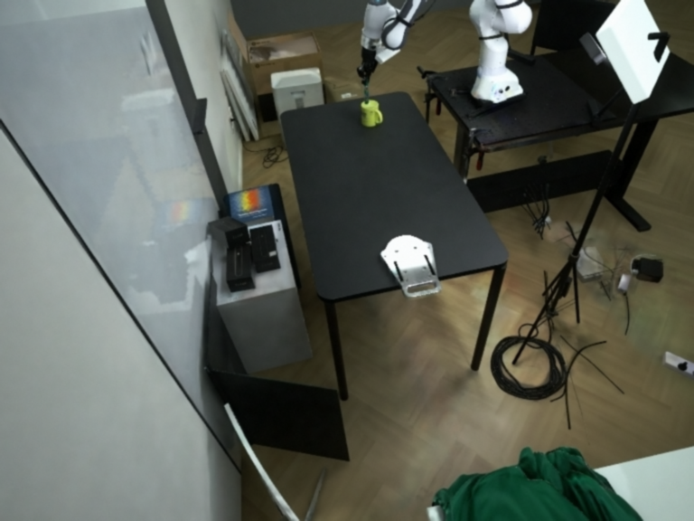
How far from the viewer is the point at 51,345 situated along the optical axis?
0.786 meters

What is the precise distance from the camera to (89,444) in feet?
2.788

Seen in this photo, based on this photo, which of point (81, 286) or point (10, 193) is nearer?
point (10, 193)

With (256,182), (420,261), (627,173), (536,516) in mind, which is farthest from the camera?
(256,182)

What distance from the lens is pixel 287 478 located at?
6.250ft

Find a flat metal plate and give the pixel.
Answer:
(400, 251)

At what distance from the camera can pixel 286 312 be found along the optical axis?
1.985m

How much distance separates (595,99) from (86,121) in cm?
203.7

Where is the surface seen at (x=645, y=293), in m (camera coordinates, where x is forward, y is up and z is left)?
(2.398, -0.170, -1.539)

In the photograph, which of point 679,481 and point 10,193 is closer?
point 10,193

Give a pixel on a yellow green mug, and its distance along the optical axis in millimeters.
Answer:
(369, 119), 2251 millimeters

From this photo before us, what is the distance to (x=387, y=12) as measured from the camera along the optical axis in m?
1.816

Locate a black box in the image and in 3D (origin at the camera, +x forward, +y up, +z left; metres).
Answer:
(238, 267), at (1.876, -0.027, 0.439)

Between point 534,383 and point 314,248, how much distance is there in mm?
1199

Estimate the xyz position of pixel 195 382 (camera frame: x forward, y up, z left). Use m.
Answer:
(1.531, -0.400, 0.498)

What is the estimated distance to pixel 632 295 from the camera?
239.6cm

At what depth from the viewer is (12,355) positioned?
0.685 m

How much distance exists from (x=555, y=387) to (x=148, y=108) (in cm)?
197.8

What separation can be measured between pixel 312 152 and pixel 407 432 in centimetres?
132.2

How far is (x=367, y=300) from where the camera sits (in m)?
2.497
